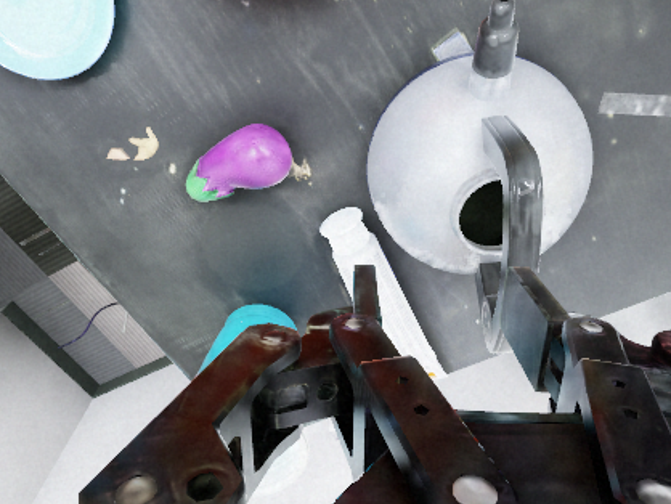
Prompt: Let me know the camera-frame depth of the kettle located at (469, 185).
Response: About 0.28 metres

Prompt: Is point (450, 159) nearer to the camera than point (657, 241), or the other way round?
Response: Point (450, 159)

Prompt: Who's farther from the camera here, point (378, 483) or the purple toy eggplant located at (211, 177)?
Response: The purple toy eggplant located at (211, 177)

